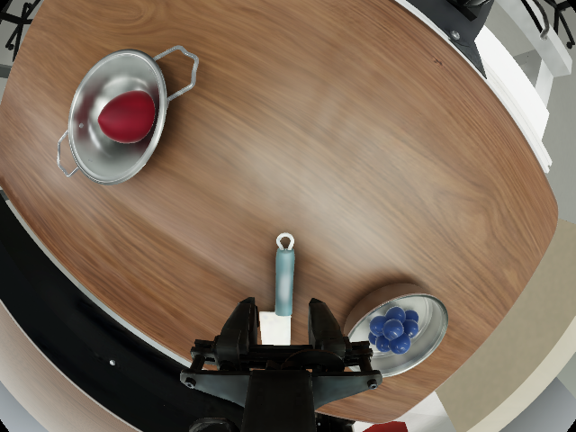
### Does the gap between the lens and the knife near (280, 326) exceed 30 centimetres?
no

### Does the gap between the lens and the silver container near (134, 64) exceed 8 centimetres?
yes

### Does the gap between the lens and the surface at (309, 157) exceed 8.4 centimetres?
yes

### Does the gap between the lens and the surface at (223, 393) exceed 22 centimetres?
no

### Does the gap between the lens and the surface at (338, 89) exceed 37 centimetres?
no

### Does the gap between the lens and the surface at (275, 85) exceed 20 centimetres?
no

